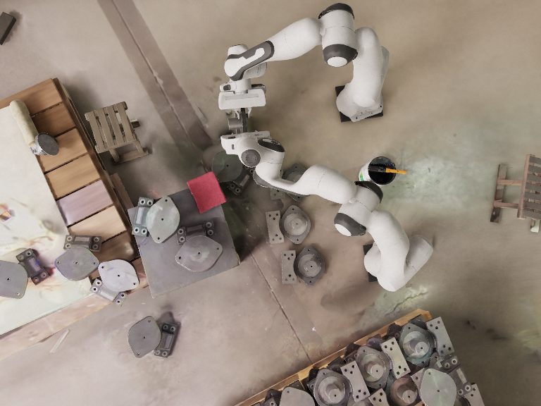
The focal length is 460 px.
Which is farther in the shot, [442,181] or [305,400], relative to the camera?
[442,181]

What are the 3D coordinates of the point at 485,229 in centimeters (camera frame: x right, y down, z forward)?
(102.3, 12.6, 220.3)

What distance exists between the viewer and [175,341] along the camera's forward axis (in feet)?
6.722

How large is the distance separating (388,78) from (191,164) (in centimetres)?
103.7

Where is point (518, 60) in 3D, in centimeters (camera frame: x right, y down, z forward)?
(123.7, -71.0, 231.0)

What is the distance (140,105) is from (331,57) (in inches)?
39.42

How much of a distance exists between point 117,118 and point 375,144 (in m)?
1.213

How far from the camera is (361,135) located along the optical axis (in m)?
2.211

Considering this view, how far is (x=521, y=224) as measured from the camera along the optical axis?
221.8cm

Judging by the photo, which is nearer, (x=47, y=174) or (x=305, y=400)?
(x=305, y=400)

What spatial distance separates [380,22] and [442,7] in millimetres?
326

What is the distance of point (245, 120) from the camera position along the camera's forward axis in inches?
77.62

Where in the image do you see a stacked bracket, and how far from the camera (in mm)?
(377,373), 1755 mm

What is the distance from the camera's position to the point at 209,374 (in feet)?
6.705

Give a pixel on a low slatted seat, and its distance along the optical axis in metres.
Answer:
(125,127), 1.886 metres

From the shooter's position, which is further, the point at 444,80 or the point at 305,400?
the point at 444,80

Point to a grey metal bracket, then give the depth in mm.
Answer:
(199, 257), 1702 mm

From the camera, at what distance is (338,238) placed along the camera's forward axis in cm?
214.9

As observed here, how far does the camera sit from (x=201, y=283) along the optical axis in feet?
6.836

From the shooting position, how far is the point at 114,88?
2152 millimetres

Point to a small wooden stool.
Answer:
(526, 187)
